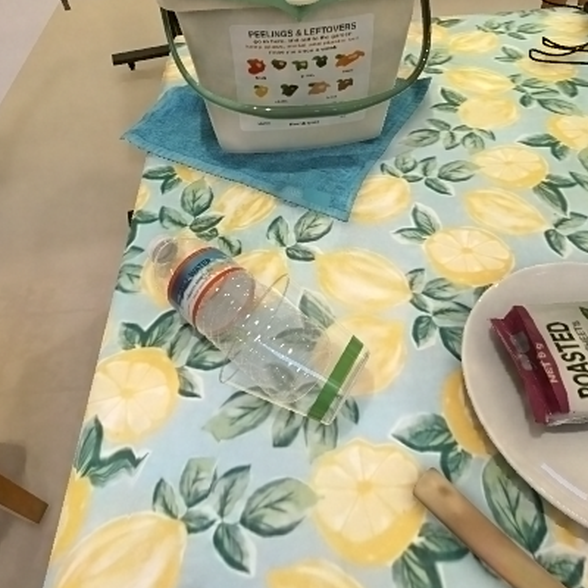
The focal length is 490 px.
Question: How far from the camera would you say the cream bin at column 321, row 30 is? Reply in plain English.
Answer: Along the camera's viewing axis, the cream bin at column 321, row 30 is 446 mm out.

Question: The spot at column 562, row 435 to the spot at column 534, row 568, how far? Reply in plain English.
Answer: The spot at column 562, row 435 and the spot at column 534, row 568 are 94 mm apart.

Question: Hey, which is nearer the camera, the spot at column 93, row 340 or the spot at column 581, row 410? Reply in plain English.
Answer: In this photo, of the spot at column 93, row 340 and the spot at column 581, row 410, the one closer to the camera is the spot at column 581, row 410.

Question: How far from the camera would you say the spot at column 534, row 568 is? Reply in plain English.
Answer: Measured from the camera, the spot at column 534, row 568 is 326 mm away.

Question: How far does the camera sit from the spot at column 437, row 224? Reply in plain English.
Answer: From where the picture was taken, the spot at column 437, row 224 is about 507 mm away.

